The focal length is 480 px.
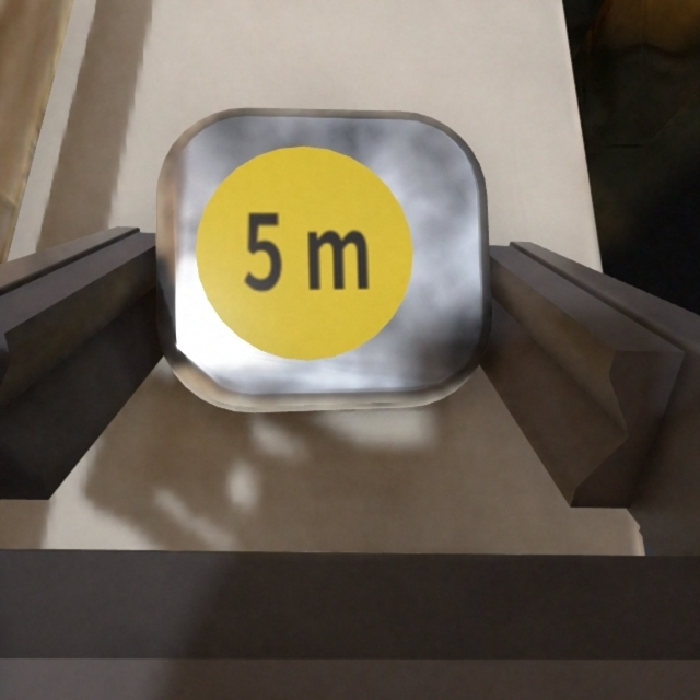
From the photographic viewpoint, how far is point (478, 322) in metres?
0.086

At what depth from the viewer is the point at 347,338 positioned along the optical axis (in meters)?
0.084

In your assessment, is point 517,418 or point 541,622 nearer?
point 541,622

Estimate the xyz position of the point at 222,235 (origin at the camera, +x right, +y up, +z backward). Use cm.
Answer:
(-2.2, 2.0, -8.3)

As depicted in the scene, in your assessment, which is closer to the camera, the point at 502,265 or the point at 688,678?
the point at 688,678

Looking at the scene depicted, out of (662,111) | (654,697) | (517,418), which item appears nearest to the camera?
(654,697)

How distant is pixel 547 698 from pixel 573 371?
0.055m

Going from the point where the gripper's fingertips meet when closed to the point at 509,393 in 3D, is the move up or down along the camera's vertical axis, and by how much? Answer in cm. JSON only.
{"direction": "down", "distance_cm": 2.3}

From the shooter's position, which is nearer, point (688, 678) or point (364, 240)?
point (688, 678)

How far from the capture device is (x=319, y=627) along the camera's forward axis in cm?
1.9

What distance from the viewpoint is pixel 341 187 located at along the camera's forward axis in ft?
0.279

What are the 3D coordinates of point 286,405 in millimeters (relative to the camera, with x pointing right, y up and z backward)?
(-11, -10, -84)

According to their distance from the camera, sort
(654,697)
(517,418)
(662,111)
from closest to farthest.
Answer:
1. (654,697)
2. (517,418)
3. (662,111)

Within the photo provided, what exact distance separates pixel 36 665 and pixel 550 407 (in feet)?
0.214

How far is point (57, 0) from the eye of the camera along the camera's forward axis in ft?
0.388

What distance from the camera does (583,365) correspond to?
59mm

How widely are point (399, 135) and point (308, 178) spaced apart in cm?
1.9

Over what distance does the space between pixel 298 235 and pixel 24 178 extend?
0.073m

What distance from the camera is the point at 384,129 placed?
8.6 centimetres

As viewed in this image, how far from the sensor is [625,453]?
0.182ft

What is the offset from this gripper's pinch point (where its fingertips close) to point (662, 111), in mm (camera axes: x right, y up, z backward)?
(574, 419, -760)

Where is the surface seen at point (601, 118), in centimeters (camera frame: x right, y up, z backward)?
(46.2, 42.6, -87.8)

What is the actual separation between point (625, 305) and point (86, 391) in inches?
2.91

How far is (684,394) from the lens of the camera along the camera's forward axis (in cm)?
5.0

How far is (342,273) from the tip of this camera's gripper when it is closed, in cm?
2.6

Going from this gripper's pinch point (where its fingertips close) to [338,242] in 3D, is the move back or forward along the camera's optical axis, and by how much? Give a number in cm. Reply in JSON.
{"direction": "back", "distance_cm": 2.5}

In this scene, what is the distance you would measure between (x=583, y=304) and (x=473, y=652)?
5.6 cm
